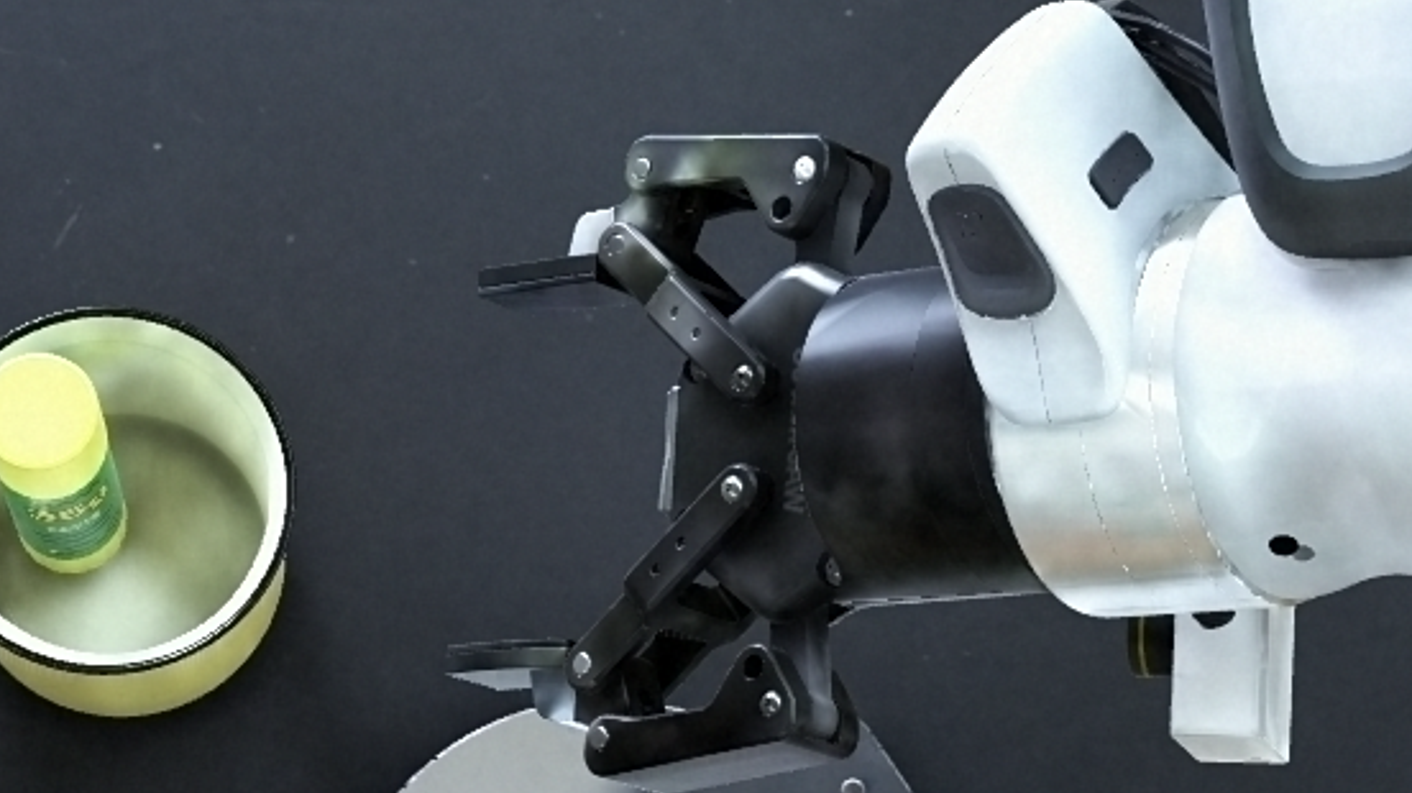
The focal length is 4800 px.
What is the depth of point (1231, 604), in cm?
101.2
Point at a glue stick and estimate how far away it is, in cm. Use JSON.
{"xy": [78, 538], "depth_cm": 124.7}
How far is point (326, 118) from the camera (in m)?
1.328
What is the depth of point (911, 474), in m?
1.031
